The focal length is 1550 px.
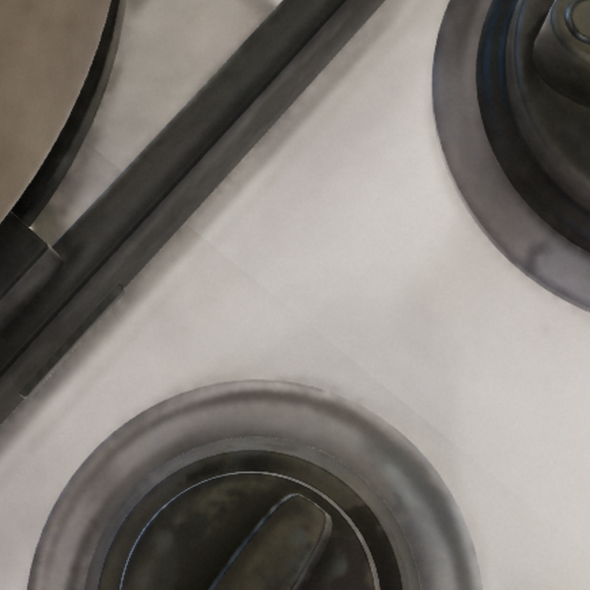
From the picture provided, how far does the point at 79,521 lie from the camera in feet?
0.581

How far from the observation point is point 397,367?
0.183 metres

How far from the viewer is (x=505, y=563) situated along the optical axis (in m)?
0.178

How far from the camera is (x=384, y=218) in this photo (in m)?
0.188

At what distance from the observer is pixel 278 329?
0.184 meters

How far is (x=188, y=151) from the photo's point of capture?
0.177 meters

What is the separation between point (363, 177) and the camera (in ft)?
0.620

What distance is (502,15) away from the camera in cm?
18.6

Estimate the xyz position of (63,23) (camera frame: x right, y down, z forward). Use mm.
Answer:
(-21, -25, 141)

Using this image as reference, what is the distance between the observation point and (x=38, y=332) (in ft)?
0.566

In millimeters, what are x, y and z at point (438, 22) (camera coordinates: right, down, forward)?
(18, -34, 194)

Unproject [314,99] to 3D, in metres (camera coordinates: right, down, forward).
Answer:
(0.002, -0.024, 0.191)
